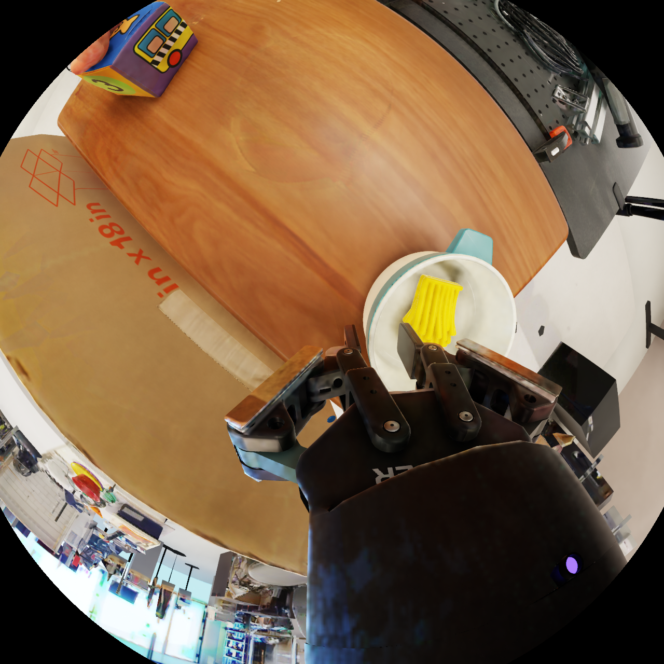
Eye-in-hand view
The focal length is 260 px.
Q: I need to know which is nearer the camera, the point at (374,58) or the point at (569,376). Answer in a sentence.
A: Of the two, the point at (374,58) and the point at (569,376), the one nearest the camera is the point at (374,58).
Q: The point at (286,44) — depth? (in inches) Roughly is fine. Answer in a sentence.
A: The camera is separated from the point at (286,44) by 5 inches.
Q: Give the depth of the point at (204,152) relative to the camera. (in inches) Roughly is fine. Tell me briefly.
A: The camera depth at the point at (204,152) is 7 inches.
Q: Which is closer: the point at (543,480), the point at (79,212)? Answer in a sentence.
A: Of the point at (543,480) and the point at (79,212), the shallower in depth is the point at (543,480).
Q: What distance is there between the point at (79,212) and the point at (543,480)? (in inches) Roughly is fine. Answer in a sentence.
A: The estimated distance from the point at (543,480) to the point at (79,212) is 14 inches.
